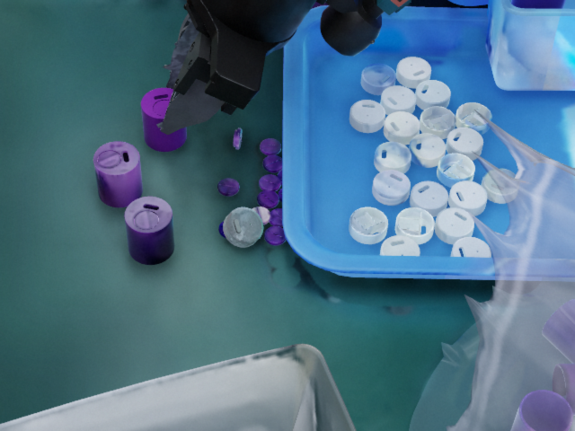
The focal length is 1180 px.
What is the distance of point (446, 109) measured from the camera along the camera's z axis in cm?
76.2

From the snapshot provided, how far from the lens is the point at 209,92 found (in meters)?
0.623

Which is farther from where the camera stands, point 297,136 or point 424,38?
point 424,38

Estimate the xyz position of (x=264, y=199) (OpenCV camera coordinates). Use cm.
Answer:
(-1.4, -1.0, 71.7)

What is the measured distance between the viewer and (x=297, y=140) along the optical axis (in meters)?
0.716

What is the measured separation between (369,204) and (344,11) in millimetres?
126

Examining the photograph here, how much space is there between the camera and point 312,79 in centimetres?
78.8

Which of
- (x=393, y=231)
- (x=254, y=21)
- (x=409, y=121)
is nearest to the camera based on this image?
(x=254, y=21)

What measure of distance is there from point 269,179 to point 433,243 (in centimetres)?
10.8

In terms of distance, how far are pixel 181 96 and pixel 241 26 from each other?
2.38 inches

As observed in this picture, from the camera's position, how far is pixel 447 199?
0.713m

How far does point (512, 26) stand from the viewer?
29.04 inches

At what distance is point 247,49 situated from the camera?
63.7cm

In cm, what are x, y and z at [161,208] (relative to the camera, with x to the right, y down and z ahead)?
(-7.2, -0.4, 67.6)

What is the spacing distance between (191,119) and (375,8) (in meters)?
0.126

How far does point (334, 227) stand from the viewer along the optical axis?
70.7 centimetres

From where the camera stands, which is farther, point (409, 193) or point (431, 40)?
point (431, 40)
